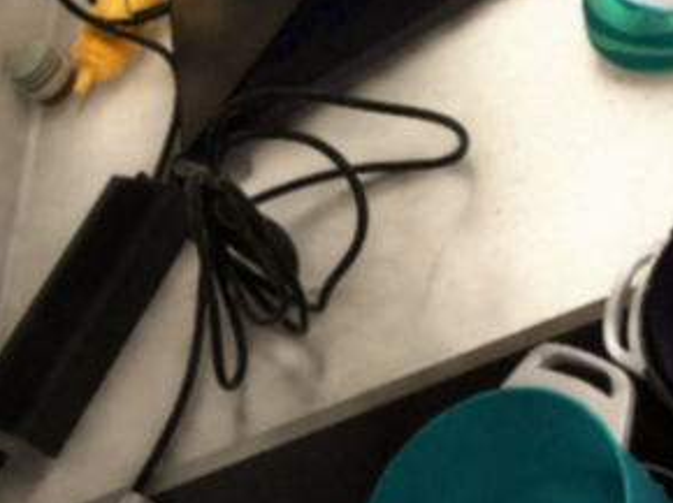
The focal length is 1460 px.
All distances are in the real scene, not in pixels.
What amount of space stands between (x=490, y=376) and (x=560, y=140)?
0.138 metres

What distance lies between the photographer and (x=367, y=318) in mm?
744

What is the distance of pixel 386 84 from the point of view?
33.14 inches

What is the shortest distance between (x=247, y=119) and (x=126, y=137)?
12.7cm

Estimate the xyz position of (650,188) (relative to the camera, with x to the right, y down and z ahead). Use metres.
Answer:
(0.149, -0.030, 0.683)

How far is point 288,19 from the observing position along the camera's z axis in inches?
32.23

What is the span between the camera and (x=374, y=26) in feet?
2.790

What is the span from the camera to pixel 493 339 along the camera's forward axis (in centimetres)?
68.8

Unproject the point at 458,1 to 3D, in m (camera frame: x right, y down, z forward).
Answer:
(0.069, -0.142, 0.824)

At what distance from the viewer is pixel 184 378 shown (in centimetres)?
78.3

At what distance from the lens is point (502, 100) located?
0.777 meters

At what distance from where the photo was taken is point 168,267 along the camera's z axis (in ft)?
2.809
